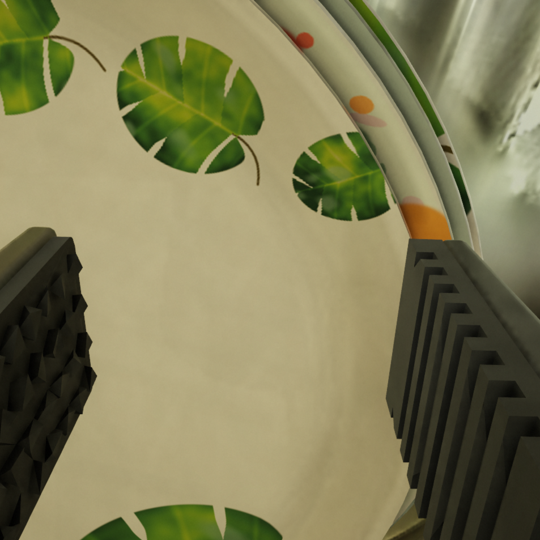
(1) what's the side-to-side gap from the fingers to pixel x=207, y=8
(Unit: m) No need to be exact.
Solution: Left: 0.01 meters
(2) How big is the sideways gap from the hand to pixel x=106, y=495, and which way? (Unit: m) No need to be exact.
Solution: Left: 0.06 meters
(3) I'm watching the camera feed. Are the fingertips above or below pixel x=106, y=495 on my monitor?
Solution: Above
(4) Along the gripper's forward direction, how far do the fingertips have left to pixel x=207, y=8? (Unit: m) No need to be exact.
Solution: Roughly 0.07 meters
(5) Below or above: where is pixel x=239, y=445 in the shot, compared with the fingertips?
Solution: Below
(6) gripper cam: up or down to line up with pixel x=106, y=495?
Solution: Down
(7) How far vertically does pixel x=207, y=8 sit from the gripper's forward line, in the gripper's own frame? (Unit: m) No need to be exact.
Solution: Up: 0.04 meters
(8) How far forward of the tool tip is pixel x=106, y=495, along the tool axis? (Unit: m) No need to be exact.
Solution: Roughly 0.08 meters
